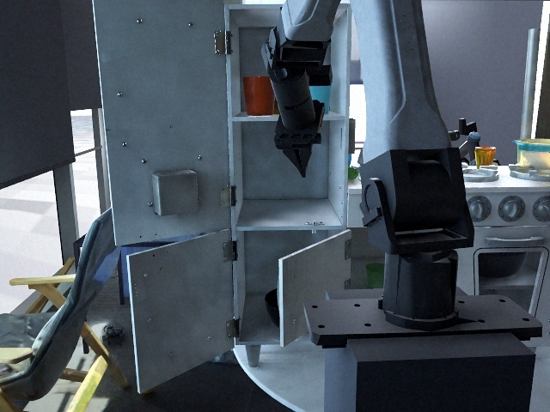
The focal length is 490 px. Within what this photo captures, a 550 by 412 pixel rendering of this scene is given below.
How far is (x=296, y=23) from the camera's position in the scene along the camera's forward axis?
2.092 feet

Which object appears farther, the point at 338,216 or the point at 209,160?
the point at 338,216

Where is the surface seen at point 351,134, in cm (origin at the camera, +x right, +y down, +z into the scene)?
(16.7, -15.6, 105.6)

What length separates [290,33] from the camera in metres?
0.653

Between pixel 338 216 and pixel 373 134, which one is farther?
pixel 338 216

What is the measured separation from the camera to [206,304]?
106.5 centimetres

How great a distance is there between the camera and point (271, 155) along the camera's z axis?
1.320m

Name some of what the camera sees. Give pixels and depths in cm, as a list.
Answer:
- small orange-yellow cup (487,159): 125.9 cm
- lounge chair (26,372): 165.0 cm

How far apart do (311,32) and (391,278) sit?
382 millimetres

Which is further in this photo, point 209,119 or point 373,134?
point 209,119

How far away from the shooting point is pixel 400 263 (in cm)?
40.7

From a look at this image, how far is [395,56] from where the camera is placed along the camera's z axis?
42.1cm

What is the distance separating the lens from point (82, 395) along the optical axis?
6.459 ft

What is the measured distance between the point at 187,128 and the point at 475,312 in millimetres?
705

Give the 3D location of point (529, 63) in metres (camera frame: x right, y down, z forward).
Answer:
(0.647, -0.361, 1.233)

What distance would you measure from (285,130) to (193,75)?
27.1 cm

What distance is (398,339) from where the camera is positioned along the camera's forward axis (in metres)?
0.400

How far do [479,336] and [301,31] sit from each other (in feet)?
1.450
